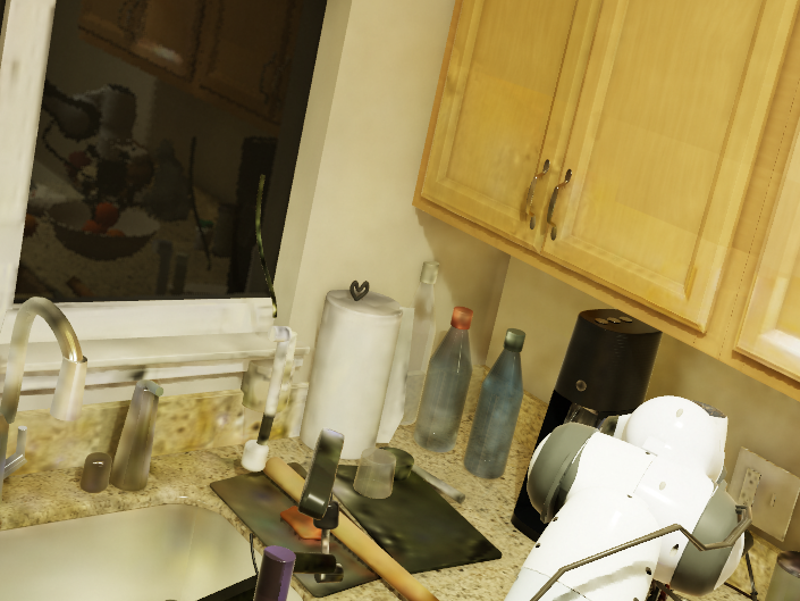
the soap dispenser seen at (137,450) depth: 2.0 meters
the soap dispenser seen at (137,450) / the blue bottle seen at (496,433) distance: 0.7 meters
the bottle seen at (441,432) real width: 0.1 meters
the bottle seen at (441,432) measured length: 0.3 meters
